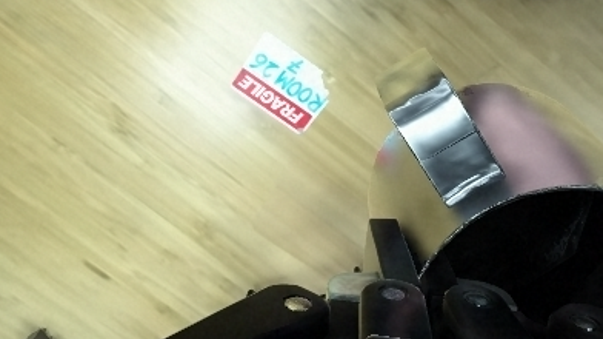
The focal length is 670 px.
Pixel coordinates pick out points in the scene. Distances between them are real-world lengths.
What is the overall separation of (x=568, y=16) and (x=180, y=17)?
0.667ft

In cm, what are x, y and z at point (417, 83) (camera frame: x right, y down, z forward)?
(2.4, -1.8, 13.8)

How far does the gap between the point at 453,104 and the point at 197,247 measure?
0.287 metres

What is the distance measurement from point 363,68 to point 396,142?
0.535 feet

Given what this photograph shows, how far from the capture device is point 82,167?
1.272 ft

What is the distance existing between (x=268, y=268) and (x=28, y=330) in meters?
0.162

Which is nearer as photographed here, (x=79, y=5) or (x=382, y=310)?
(x=382, y=310)

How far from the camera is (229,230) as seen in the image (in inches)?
15.55

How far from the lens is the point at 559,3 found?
1.127ft

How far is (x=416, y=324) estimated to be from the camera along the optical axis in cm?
11.5

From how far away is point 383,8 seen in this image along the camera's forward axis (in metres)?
0.349

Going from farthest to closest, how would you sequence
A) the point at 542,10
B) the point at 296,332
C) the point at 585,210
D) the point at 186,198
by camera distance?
the point at 186,198, the point at 542,10, the point at 585,210, the point at 296,332

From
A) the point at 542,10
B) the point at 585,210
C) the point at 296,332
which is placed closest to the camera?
the point at 296,332

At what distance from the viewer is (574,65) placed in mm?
353

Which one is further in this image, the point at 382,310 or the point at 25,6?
the point at 25,6

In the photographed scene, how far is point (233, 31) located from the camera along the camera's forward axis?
357 mm

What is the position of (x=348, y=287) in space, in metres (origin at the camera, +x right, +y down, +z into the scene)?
(0.010, 0.024, 0.137)

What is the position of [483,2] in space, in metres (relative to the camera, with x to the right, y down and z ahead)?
(0.094, -0.086, 0.345)

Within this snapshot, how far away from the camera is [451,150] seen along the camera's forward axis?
13.6 cm

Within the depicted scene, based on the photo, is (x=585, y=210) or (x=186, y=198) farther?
(x=186, y=198)

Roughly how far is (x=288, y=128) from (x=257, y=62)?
41 millimetres

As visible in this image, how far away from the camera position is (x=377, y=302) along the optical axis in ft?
0.398

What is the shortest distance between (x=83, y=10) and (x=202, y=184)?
0.380 feet
